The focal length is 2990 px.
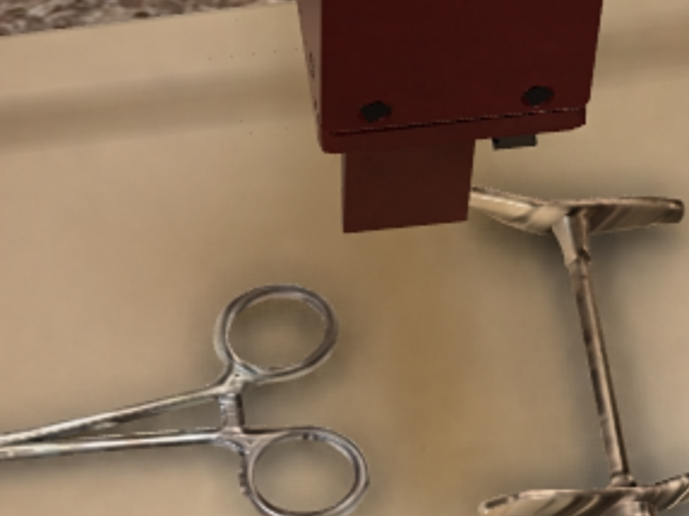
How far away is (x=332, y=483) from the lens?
66.7cm

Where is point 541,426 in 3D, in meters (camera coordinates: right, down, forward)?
(0.045, 0.038, 0.676)

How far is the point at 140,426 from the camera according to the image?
2.213ft

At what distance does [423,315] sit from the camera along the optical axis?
0.692 meters

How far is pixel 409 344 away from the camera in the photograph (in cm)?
68.8

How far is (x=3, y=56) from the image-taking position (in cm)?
71.4

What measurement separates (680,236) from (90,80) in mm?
145

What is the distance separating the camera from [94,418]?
0.670m

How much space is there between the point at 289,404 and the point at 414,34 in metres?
0.240

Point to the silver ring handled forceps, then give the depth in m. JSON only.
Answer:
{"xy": [234, 416], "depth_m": 0.671}

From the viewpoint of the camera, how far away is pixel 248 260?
2.296 feet

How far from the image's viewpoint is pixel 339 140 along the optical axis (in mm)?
468

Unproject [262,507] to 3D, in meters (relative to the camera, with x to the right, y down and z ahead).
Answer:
(-0.018, 0.055, 0.659)

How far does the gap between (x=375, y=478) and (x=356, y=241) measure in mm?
64
